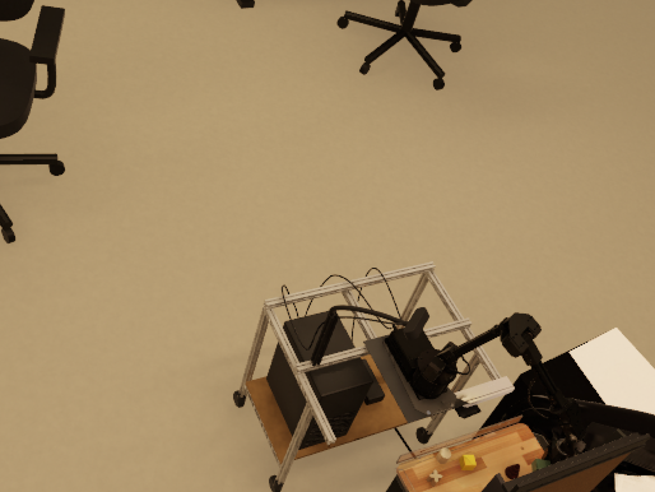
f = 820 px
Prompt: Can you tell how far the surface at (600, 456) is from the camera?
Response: approx. 1.63 metres

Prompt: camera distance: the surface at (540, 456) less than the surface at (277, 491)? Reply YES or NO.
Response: YES

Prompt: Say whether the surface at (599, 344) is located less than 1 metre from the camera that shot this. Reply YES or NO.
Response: NO

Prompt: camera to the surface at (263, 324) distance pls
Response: approx. 2.24 metres

